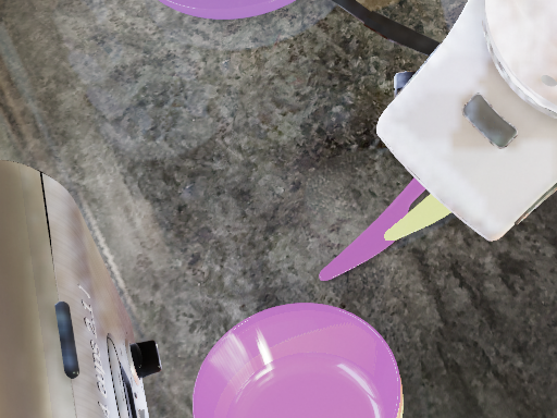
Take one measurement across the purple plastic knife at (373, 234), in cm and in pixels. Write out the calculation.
Actual size ≈ 1.9 cm
Edge pixels: (367, 228), (386, 247)
Size in pixels = √((386 − 367)² + (247 − 228)²) = 27 px
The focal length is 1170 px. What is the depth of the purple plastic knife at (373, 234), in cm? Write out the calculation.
Depth = focal length × actual size / size in pixels = 1170 × 1.9 / 27 = 82.3 cm
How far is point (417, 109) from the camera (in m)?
0.429
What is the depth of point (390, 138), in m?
0.434
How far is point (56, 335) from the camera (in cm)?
37.8
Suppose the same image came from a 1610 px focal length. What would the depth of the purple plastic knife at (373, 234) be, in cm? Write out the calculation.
Depth = focal length × actual size / size in pixels = 1610 × 1.9 / 27 = 113.3 cm
